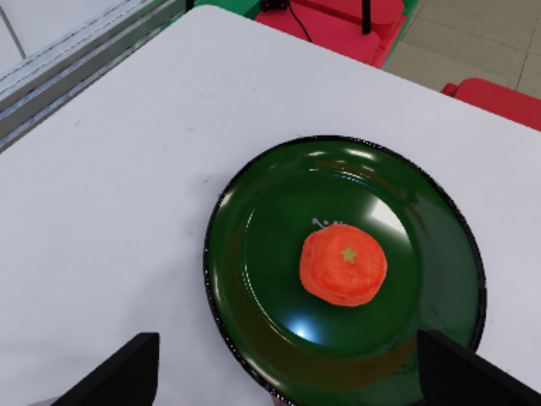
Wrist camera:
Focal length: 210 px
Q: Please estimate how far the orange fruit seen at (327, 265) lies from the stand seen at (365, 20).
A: Around 538mm, point to point.
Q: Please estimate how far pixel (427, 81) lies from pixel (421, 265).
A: Around 1254mm, point to point.
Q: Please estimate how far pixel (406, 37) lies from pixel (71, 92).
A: Around 1547mm, point to point.
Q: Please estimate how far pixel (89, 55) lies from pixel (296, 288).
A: Around 574mm, point to point.
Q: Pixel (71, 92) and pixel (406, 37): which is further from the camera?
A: The farther one is pixel (406, 37).
